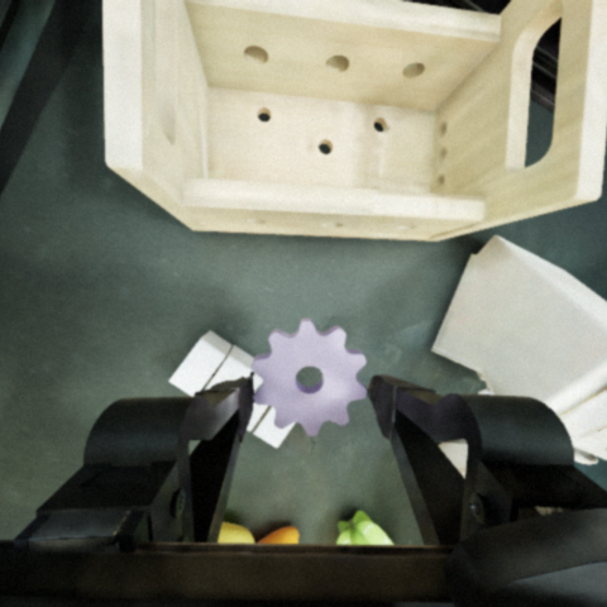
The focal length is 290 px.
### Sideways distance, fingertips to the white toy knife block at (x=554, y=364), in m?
0.13 m right

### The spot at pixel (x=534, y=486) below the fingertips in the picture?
yes

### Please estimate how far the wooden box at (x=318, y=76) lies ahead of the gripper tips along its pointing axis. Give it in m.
approx. 0.08 m

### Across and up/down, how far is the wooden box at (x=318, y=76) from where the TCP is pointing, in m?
0.01 m right; 0.19 m up

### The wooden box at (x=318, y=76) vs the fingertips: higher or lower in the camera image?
higher

